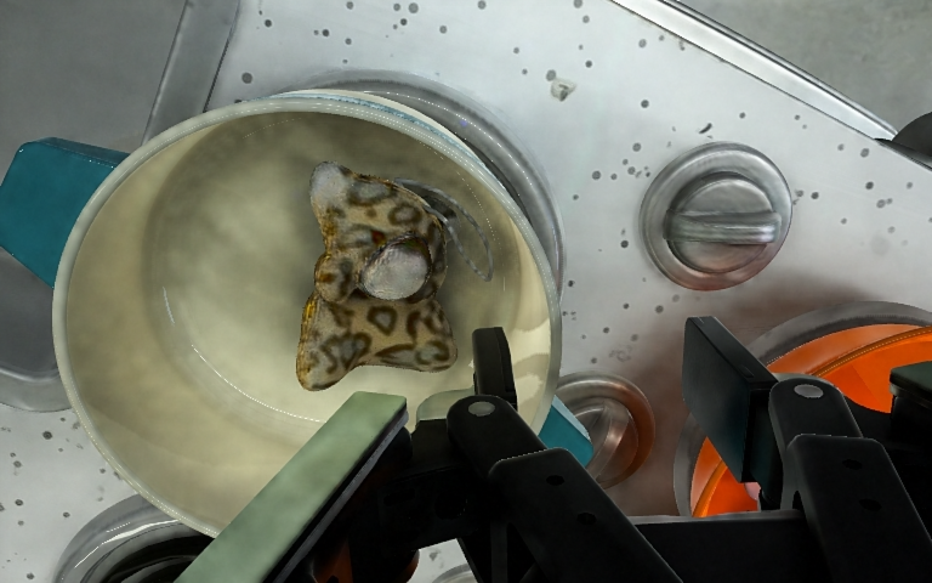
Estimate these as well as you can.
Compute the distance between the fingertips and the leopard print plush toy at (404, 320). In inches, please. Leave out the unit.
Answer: 2.6
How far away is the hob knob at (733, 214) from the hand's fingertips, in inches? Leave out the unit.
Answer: 4.0
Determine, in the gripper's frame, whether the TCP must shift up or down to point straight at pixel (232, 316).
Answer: down
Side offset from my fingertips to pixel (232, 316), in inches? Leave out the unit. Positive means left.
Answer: 4.1
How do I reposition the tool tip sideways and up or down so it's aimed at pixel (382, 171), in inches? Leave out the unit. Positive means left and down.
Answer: [2.1, -1.3]
